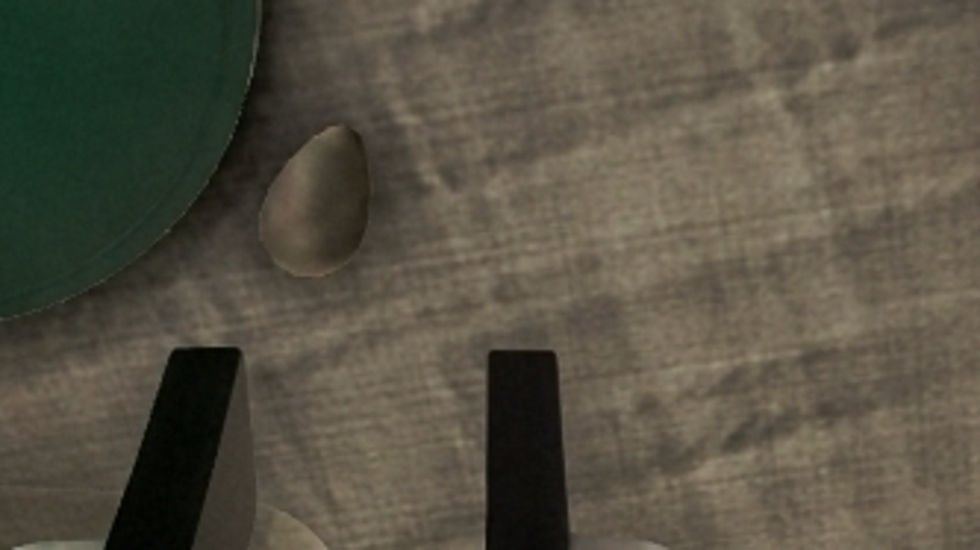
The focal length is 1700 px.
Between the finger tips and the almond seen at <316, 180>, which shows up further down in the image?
The finger tips are further down in the image.
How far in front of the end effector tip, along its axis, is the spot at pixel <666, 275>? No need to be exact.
Approximately 0.03 m.
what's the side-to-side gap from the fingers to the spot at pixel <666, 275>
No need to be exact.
Best guess: 0.03 m to the right.
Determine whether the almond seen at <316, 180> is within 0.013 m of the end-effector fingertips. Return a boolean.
false
